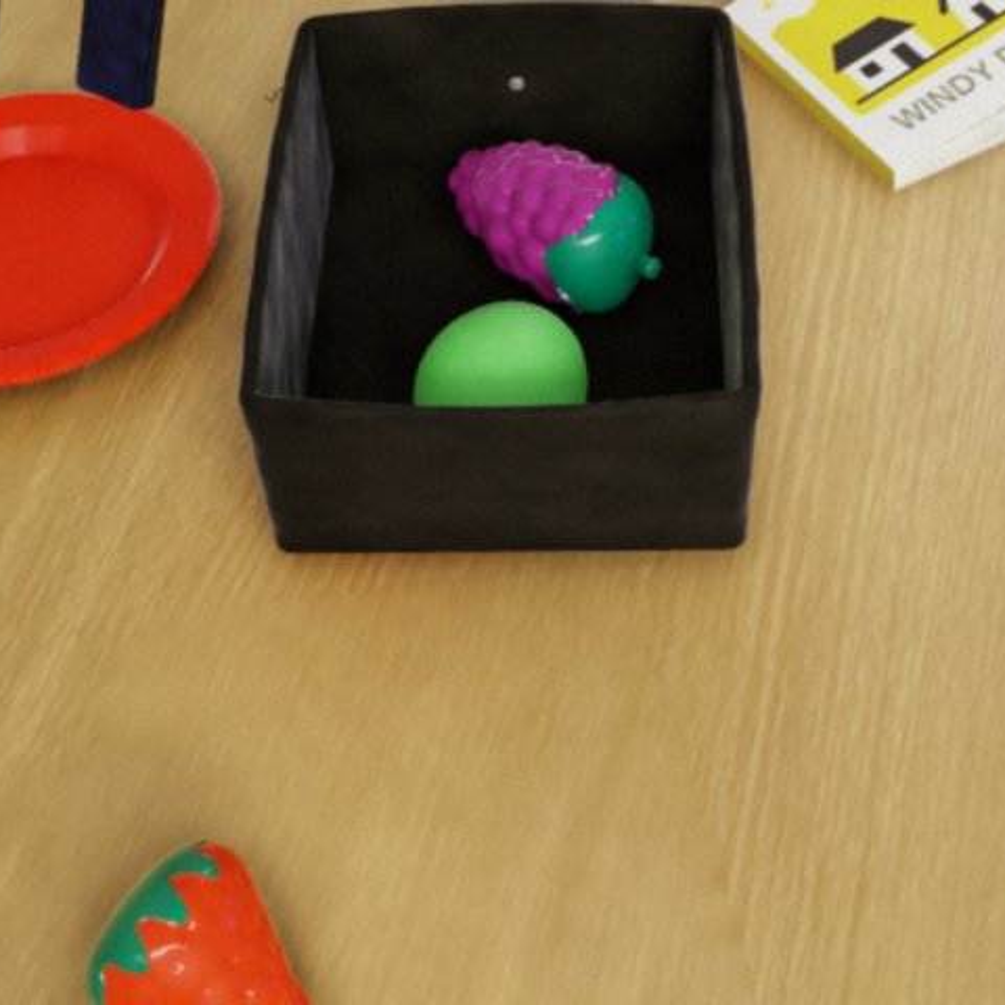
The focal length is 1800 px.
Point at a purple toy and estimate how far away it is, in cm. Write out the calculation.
Position in the image: (606, 225)
Endpoints: (519, 278), (592, 163)
Size in pixels = √((592 - 519)² + (278 - 163)²) = 136 px
Actual size ≈ 4.1 cm
Distance from the camera = focal length × actual size / size in pixels = 1800 × 4.1 / 136 = 54.3 cm
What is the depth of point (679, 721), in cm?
47.5
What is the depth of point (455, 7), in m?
0.563
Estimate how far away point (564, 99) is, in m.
0.586
